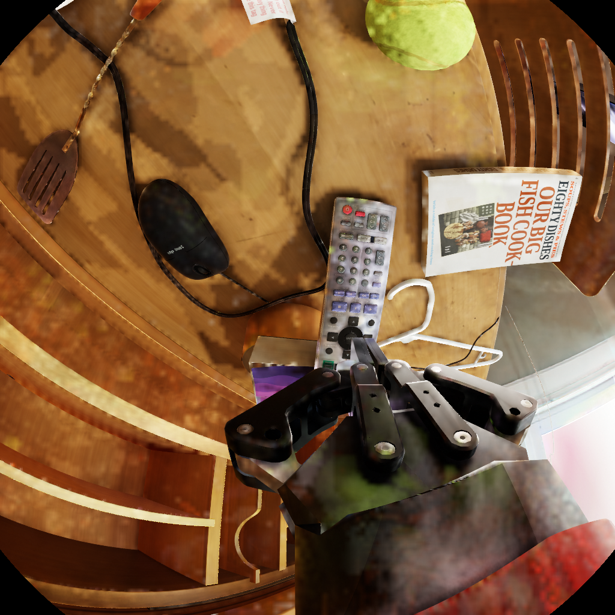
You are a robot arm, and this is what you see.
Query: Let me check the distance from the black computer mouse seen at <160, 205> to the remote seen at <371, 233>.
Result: approximately 170 mm
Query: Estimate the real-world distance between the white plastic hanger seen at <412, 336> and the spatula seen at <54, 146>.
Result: approximately 463 mm
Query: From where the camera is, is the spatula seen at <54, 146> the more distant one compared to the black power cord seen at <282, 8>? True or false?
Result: true
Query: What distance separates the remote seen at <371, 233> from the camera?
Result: approximately 203 mm
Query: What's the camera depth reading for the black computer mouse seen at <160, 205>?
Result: approximately 181 mm
